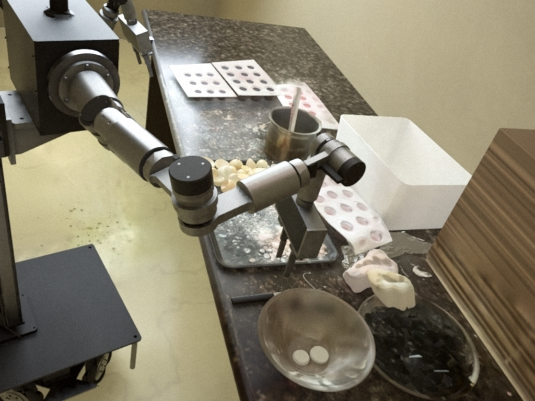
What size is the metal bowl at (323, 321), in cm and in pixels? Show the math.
Actual size: about 24.4 cm
Edges: (260, 311), (372, 367)
Size in pixels = sqrt((372 - 260)^2 + (367 - 311)^2) = 125 px
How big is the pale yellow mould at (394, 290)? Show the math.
Actual size: about 10.8 cm
Edges: (370, 284), (414, 296)
Size in pixels = sqrt((414 - 370)^2 + (296 - 284)^2) = 46 px
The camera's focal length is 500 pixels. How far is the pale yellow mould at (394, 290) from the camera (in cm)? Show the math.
Distance from the camera = focal length * actual size / size in pixels = 500 * 10.8 / 46 = 117.4 cm
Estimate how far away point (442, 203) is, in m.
1.419
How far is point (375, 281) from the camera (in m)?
1.177
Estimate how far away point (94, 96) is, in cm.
99.9
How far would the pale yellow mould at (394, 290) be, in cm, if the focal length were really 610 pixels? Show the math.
Distance from the camera = focal length * actual size / size in pixels = 610 * 10.8 / 46 = 143.2 cm
